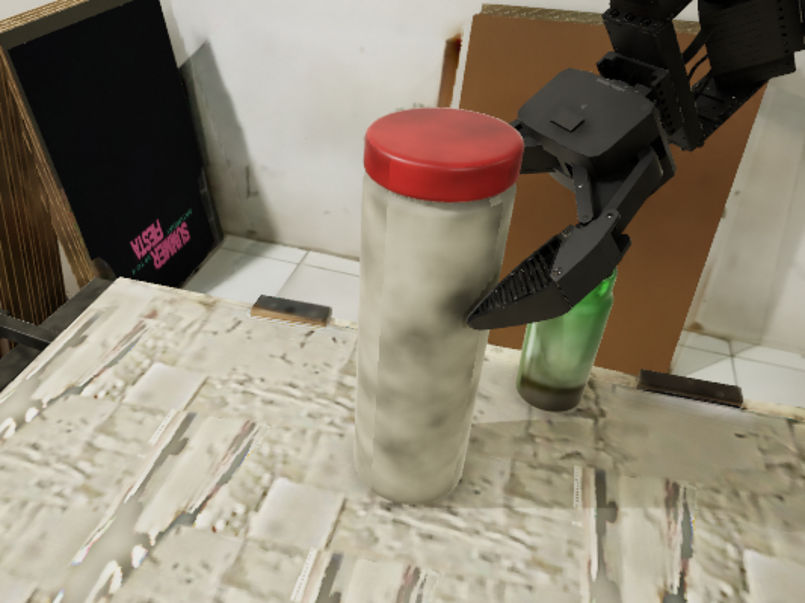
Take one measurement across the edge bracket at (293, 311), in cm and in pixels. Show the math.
Actual size: about 8.1 cm
Edge pixels: (252, 305), (330, 317)
Apparent size = sqrt((330 - 252)^2 + (317 - 305)^2) = 79 px
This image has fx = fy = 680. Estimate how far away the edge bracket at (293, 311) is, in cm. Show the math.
Depth = focal length * actual size / apparent size = 680 * 8.1 / 79 = 69.7 cm
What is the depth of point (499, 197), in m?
0.365
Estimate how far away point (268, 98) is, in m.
1.936
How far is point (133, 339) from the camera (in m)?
0.661
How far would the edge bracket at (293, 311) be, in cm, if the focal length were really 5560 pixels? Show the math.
Depth = focal length * actual size / apparent size = 5560 * 8.1 / 79 = 570.1 cm
